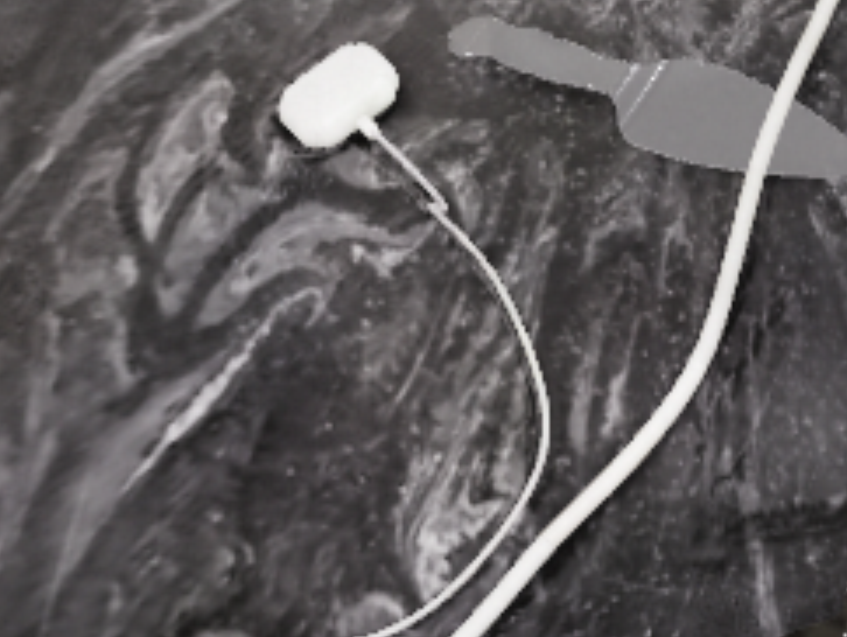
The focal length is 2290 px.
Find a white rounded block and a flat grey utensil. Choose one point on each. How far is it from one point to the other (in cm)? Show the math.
White rounded block: pixel (334, 96), depth ~ 115.7 cm
Flat grey utensil: pixel (666, 99), depth ~ 112.9 cm
Offset in the image plane ~ 16.8 cm
Depth offset = 115.7 - 112.9 = 2.8 cm
Total distance = sqrt(offset in the image plane**2 + depth offset**2) = sqrt(16.8**2 + 2.8**2) = 17.0 cm
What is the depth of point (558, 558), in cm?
98.4
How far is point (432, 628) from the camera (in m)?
0.977
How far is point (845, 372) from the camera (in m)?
1.009
